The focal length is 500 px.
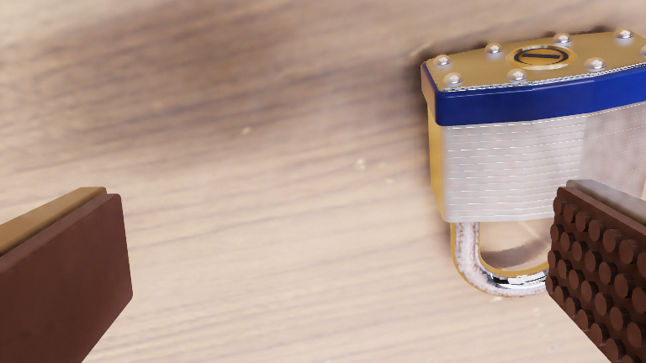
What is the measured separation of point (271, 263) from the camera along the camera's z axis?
164 millimetres

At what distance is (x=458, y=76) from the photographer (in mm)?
107

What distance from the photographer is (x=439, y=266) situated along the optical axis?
16.5cm

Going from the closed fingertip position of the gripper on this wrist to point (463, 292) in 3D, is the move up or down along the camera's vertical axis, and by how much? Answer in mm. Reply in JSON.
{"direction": "down", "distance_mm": 30}

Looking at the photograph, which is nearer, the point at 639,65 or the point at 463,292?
the point at 639,65

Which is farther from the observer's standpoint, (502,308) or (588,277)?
(502,308)

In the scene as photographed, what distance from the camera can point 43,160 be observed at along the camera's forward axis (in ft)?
0.47

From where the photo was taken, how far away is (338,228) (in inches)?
6.16

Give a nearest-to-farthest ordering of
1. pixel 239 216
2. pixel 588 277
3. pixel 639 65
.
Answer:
pixel 588 277 < pixel 639 65 < pixel 239 216

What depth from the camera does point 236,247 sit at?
0.16 m

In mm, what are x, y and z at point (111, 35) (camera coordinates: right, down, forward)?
(-52, -36, 123)

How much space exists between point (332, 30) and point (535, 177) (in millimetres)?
60

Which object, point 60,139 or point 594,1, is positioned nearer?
point 594,1

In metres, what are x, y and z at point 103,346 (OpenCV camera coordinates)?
(-0.082, 0.062, 0.187)

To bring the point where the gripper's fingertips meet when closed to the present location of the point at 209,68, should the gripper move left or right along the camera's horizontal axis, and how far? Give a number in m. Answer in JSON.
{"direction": "left", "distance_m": 0.031}

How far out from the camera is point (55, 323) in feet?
0.21

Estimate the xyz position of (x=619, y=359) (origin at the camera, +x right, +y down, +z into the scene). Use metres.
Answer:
(0.040, 0.024, 0.067)

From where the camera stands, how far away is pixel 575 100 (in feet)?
0.34

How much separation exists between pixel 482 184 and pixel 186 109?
79 mm

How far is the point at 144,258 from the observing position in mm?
163

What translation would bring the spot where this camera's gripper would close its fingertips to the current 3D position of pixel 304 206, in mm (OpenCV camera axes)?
(-8, 0, 51)

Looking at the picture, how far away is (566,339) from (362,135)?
0.12 metres

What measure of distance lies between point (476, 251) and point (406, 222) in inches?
0.95

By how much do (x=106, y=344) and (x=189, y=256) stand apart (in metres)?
0.06

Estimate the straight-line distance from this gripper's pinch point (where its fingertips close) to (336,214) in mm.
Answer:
53

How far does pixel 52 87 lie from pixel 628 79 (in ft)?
0.45

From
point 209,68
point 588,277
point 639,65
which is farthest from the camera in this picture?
point 209,68
